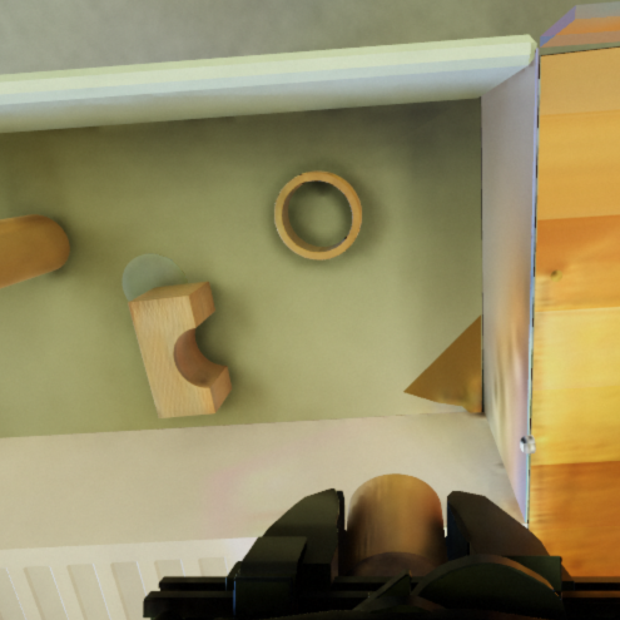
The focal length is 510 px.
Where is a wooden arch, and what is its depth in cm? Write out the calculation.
Location: (165, 311)
Endpoints: (167, 285), (194, 415)
Size in pixels = sqrt((194 - 167)**2 + (415 - 285)**2) = 133 px
Physical size ~ 6.6 cm
Distance = focal length * physical size / size in pixels = 510 * 6.6 / 133 = 25.3 cm
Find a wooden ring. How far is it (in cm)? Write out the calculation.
Location: (287, 192)
Endpoints: (318, 170), (318, 258)
Size in pixels = 258 - 170 = 88 px
Physical size ~ 4.0 cm
Distance = focal length * physical size / size in pixels = 510 * 4.0 / 88 = 23.2 cm
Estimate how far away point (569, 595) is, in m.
0.102
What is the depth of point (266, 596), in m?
0.097
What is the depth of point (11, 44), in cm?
62.7
